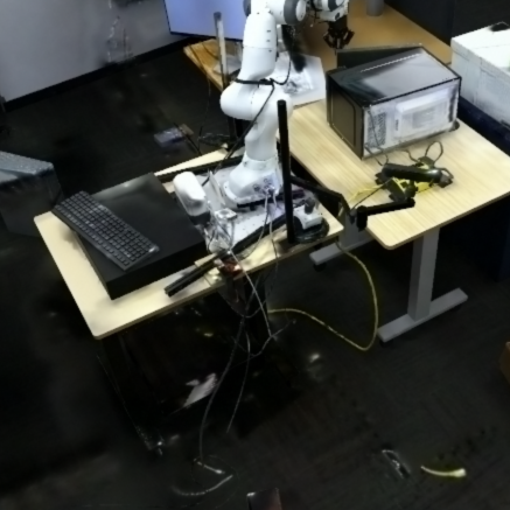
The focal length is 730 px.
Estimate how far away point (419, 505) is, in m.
2.75
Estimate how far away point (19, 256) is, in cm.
379.2
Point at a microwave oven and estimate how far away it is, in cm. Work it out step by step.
Pixel: (411, 103)
Opposite edges: (326, 106), (459, 98)
Size in the image = sqrt((459 - 326)**2 + (106 - 98)**2) = 133 px
Real size ~ 51.8 cm
Depth = focal length * real size / size in the image = 730 * 51.8 / 133 = 284.3 cm
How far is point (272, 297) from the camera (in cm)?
353.2
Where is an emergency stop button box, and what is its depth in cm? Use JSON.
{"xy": [306, 221], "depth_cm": 249.2}
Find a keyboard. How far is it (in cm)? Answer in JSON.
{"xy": [124, 252], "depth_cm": 238.7}
